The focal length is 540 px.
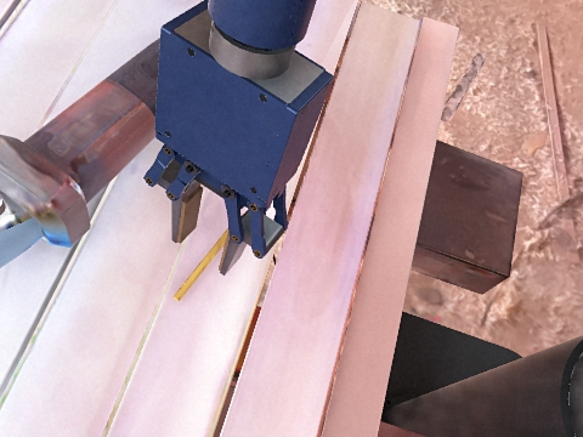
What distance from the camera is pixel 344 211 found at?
47.9cm

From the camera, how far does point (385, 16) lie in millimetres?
581

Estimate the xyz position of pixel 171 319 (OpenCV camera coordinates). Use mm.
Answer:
(-91, 78, 420)

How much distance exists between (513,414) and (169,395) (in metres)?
0.320

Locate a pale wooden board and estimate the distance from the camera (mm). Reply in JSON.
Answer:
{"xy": [277, 353], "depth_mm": 422}

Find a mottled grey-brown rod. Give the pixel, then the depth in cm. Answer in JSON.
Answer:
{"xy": [459, 90], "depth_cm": 70.6}

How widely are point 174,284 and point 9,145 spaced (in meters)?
0.152

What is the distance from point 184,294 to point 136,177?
0.365 ft

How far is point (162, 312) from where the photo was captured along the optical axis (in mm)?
422

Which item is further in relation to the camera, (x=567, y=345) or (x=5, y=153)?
(x=567, y=345)

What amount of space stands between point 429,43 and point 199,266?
0.361 metres

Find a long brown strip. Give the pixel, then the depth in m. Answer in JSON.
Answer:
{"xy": [555, 134], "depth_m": 1.808}

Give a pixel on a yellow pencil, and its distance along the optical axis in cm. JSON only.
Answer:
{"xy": [211, 255], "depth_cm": 43.9}

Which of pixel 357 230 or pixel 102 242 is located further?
pixel 357 230

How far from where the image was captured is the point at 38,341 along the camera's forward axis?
402 millimetres

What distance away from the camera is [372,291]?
46.1cm

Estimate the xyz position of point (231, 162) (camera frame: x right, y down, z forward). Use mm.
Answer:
(-34, -32, 310)

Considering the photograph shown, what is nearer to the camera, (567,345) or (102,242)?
(102,242)

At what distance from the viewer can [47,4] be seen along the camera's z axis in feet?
1.730

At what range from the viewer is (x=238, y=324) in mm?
426

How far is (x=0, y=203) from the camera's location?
0.363 metres
